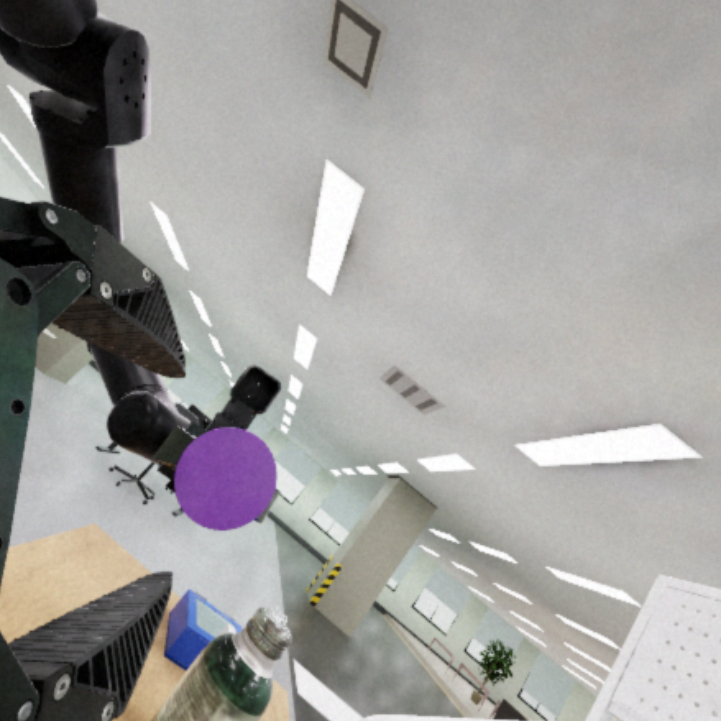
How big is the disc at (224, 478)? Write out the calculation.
True size: about 6.2 cm
Edges: (190, 444), (260, 514)
Apparent size = sqrt((260 - 190)^2 + (514 - 444)^2) = 99 px
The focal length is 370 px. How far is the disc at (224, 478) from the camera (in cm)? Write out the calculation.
Depth = focal length * true size / apparent size = 370 * 6.2 / 99 = 23.2 cm
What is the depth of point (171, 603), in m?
0.53
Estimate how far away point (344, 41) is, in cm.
148.1
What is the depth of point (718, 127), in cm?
101.7
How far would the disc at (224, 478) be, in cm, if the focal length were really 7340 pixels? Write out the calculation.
Depth = focal length * true size / apparent size = 7340 * 6.2 / 99 = 459.7 cm
